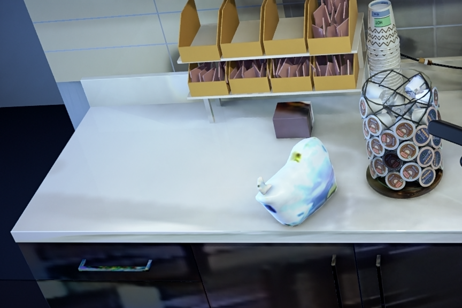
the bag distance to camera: 1.83 m.
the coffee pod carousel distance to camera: 1.87 m.
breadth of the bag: 0.14 m.
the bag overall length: 0.21 m.
